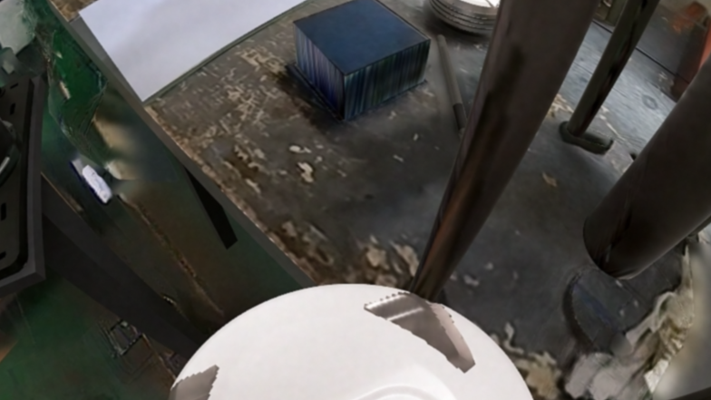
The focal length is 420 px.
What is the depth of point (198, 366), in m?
0.076
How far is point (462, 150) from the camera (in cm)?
11.6
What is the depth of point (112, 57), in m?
0.339
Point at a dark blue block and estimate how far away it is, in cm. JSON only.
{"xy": [337, 43], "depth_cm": 27.5}
